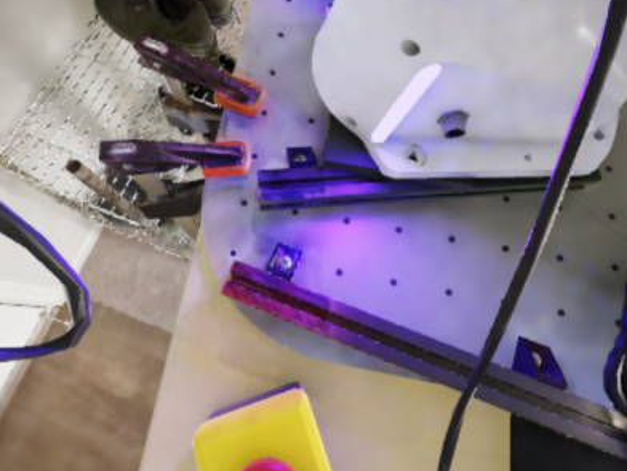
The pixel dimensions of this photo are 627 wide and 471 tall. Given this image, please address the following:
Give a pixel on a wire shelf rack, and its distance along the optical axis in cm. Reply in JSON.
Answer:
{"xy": [146, 223], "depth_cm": 73.8}

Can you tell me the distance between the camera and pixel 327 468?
0.660 feet

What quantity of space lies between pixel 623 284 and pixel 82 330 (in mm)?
351

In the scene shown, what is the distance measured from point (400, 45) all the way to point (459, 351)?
7.36 inches

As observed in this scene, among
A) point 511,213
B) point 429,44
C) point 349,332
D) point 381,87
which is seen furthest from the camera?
point 511,213

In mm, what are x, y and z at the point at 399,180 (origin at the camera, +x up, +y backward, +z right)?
(41, -272, 60)

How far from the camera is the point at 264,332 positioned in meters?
0.261

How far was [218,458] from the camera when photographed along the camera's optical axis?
0.640 ft

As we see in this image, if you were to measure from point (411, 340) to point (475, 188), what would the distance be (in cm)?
11.9

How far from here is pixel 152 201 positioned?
327mm

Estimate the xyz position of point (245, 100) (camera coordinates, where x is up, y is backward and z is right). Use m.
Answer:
(0.111, -0.290, -0.058)

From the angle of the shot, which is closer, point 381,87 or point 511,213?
point 381,87

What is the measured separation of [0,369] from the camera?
1.080m

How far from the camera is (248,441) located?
0.198 m

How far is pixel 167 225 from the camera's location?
1.118 m

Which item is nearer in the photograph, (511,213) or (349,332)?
(349,332)

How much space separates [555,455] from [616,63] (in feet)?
0.801

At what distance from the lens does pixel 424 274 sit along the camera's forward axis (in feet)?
0.924
